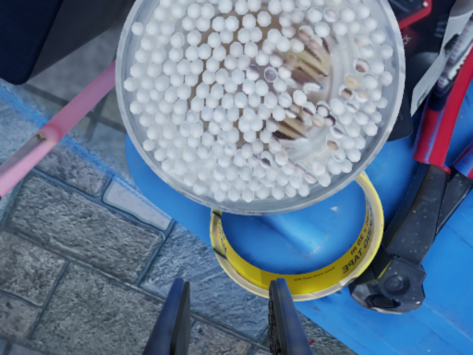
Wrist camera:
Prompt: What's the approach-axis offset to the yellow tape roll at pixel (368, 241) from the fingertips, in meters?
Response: 0.06 m

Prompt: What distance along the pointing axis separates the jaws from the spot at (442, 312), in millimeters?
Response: 83 mm

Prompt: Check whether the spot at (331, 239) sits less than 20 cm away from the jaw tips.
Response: yes

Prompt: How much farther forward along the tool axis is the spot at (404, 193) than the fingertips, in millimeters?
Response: 67 mm

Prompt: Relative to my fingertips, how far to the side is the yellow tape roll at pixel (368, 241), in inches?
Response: 3 in right

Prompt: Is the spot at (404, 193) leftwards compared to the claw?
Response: no

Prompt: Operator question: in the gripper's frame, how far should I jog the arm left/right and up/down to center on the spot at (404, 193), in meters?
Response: 0.09 m right; 0.03 m up

